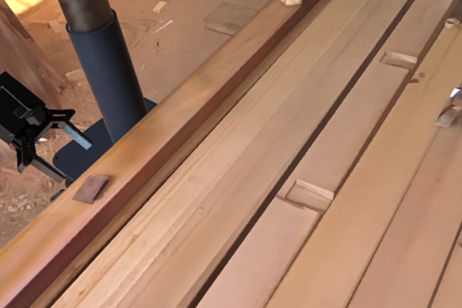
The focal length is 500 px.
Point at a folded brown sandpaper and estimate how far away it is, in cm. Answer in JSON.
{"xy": [87, 196], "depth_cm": 96.0}
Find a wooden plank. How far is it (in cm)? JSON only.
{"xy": [127, 175], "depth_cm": 100.1}
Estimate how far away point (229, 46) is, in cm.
131.4
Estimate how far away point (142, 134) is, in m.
1.090
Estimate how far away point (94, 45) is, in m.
1.487
